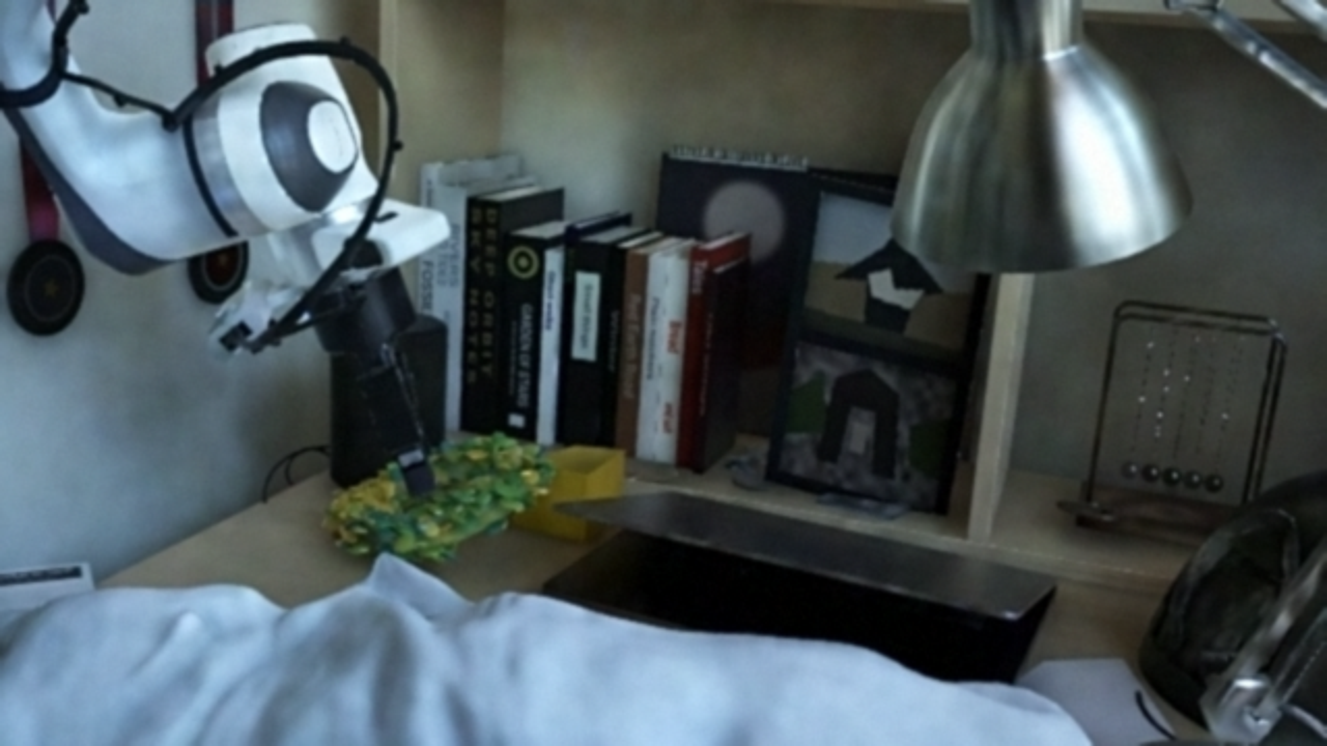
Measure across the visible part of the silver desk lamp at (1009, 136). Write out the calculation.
Physical size ≈ 11.8 cm
Edges: (910, 136), (1168, 136)
Size in pixels = 1168 − 910 = 258 px
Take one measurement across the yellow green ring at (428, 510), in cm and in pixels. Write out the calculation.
Physical size ≈ 18.3 cm
Edges: (340, 548), (548, 460)
Size in pixels = √((548 − 340)² + (548 − 460)²) = 226 px
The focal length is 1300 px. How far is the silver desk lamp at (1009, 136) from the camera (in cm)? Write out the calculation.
Distance = focal length × physical size ÷ size in pixels = 1300 × 11.8 ÷ 258 = 59.5 cm
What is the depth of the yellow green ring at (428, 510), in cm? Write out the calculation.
Distance = focal length × physical size ÷ size in pixels = 1300 × 18.3 ÷ 226 = 105.3 cm
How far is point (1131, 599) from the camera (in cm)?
108.4
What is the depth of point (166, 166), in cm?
80.9
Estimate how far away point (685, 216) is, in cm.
139.9
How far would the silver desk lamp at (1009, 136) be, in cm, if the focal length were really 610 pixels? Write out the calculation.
Distance = focal length × physical size ÷ size in pixels = 610 × 11.8 ÷ 258 = 27.9 cm
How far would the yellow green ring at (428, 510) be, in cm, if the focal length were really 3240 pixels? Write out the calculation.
Distance = focal length × physical size ÷ size in pixels = 3240 × 18.3 ÷ 226 = 262.4 cm
